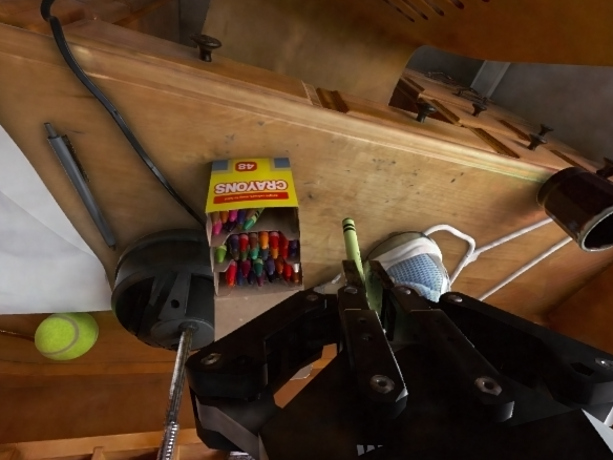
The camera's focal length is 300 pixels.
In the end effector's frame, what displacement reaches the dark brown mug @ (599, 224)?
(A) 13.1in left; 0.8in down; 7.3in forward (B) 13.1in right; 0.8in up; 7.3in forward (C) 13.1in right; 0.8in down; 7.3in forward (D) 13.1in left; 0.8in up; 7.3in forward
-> C
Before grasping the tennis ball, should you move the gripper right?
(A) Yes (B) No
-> B
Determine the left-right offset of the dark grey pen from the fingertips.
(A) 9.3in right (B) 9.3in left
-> B
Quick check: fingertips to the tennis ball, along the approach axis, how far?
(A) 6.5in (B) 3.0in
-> A
